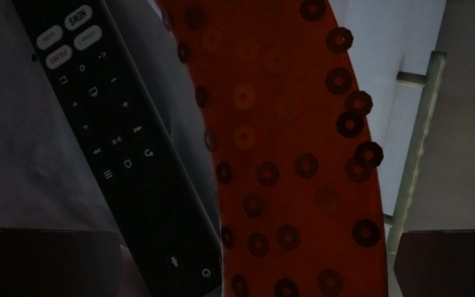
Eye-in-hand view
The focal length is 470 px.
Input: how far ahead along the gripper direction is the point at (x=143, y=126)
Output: 8.5 cm
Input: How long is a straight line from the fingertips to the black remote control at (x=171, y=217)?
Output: 8.8 cm
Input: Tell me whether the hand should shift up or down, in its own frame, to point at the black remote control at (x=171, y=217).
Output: Down
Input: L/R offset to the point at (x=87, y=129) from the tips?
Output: Left: 6.8 cm
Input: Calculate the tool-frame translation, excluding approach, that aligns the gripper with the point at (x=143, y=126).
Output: Left: 4.2 cm and down: 1.5 cm
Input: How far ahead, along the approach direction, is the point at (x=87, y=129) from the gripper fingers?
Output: 9.2 cm
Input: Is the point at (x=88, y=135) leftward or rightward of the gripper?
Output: Left
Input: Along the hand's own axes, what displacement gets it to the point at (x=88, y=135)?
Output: Left: 6.7 cm, down: 2.3 cm and forward: 9.1 cm
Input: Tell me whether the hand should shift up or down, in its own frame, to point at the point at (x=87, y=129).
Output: Down
